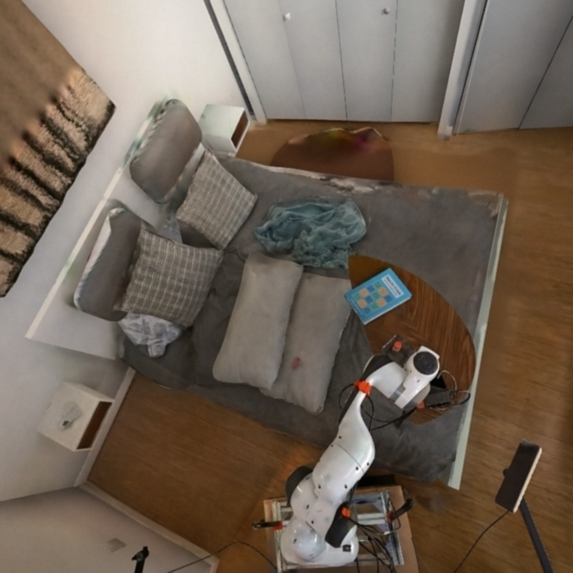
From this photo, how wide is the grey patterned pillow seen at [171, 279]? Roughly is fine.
0.4 m
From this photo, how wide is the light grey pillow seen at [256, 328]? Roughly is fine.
0.3 m
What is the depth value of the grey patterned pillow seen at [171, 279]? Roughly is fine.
2.1 m
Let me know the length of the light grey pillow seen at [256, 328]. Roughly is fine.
0.7 m
